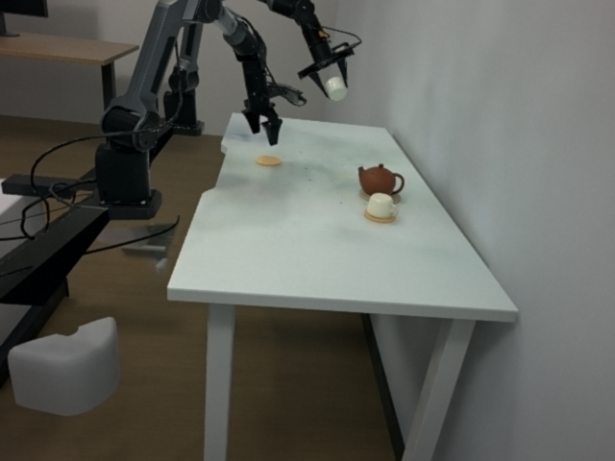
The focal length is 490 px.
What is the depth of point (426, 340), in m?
1.294
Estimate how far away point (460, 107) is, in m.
1.184
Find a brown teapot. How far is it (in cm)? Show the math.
Location: (368, 180)
Edge pixels: (359, 179), (403, 188)
Apparent span = √((403 - 359)² + (188 - 179)²) = 45 px
True span ≈ 11.0 cm
Depth = focal length · true span / apparent span = 490 · 11.0 / 45 = 119.8 cm
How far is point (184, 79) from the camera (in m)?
1.446
